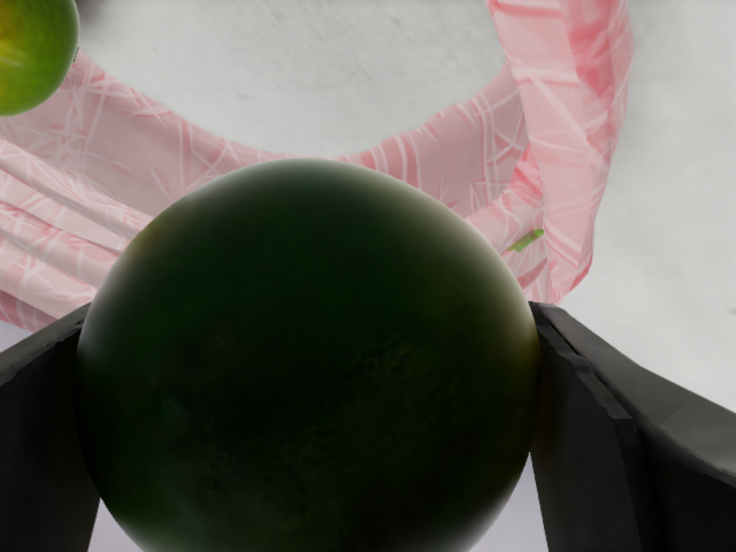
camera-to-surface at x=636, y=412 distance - 9.1 cm
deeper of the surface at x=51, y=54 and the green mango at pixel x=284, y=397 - the surface at x=51, y=54
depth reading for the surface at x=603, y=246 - 38.5 cm
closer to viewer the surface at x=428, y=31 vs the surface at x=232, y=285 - the surface at x=232, y=285
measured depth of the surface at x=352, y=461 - 9.6 cm
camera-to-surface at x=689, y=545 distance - 7.7 cm
